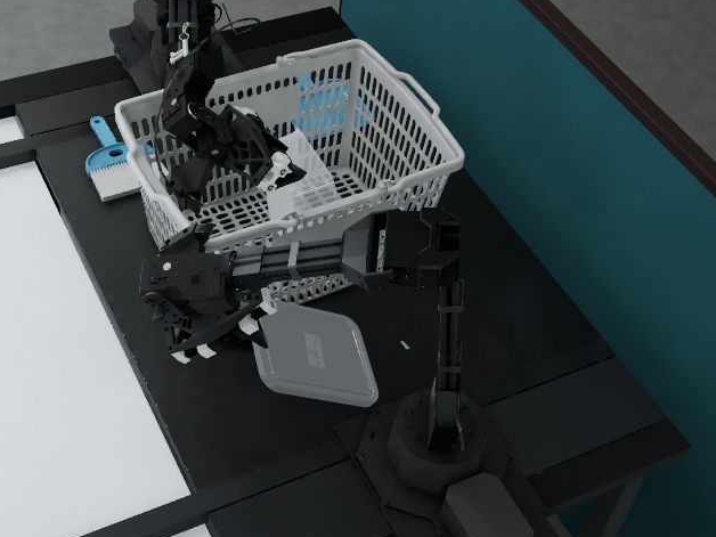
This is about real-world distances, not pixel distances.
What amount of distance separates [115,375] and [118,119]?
0.38 m

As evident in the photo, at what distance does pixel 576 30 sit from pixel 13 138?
1000 millimetres

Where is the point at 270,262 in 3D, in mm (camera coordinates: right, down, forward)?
(-102, -7, 1325)

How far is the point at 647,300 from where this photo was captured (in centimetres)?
186.9

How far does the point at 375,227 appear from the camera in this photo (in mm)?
1324

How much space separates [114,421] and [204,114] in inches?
18.19

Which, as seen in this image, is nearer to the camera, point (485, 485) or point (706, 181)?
point (485, 485)

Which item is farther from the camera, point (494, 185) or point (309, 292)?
point (494, 185)

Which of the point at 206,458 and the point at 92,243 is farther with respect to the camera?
the point at 92,243

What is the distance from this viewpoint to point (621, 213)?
186.2 cm

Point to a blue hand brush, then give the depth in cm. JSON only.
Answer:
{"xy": [105, 172], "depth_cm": 193.3}

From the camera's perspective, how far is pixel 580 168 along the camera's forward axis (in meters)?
1.93

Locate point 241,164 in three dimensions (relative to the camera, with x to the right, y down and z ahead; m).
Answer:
(-0.168, -0.149, 1.634)

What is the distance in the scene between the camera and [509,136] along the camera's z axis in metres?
2.10

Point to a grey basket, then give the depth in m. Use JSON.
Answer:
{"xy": [281, 99], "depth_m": 1.853}

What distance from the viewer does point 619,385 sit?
1732mm

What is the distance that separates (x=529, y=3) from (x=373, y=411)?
2.480 ft

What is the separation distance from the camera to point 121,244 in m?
1.84

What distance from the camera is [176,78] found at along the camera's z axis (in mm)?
1582
